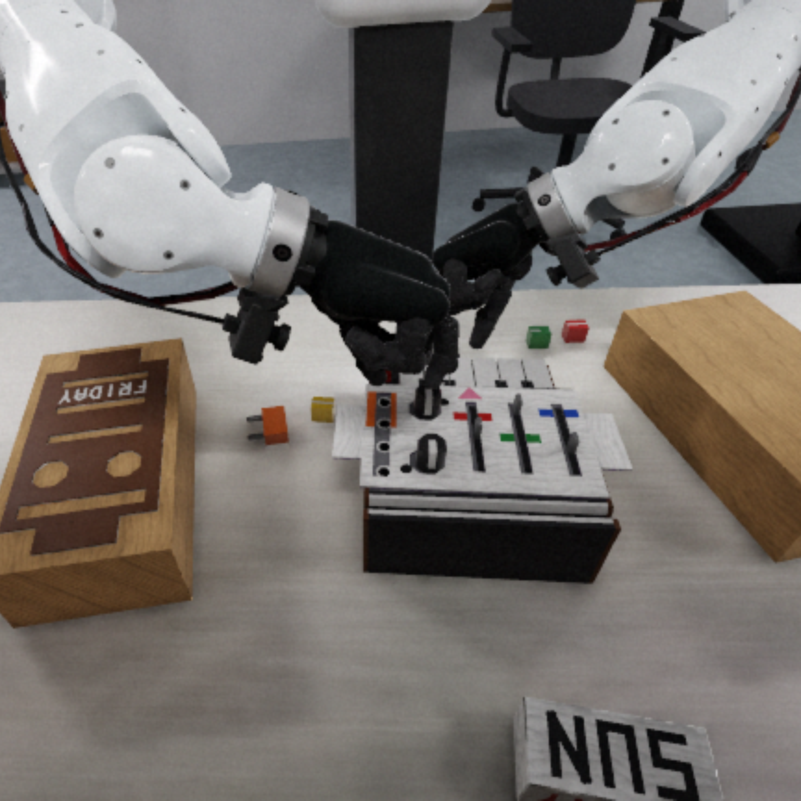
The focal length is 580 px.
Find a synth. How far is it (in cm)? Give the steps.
Location: (508, 534)
Endpoints: (363, 530), (613, 542)
Size in the image = sqrt((613 - 363)^2 + (542 - 530)^2) = 250 px
Actual size ≈ 19.1 cm
Distance from the camera = focal length * actual size / size in the image = 580 * 19.1 / 250 = 44.3 cm
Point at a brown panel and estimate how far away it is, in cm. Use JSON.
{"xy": [60, 527], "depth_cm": 45.8}
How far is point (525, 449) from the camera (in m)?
0.50
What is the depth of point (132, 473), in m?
0.49
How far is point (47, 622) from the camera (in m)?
0.49
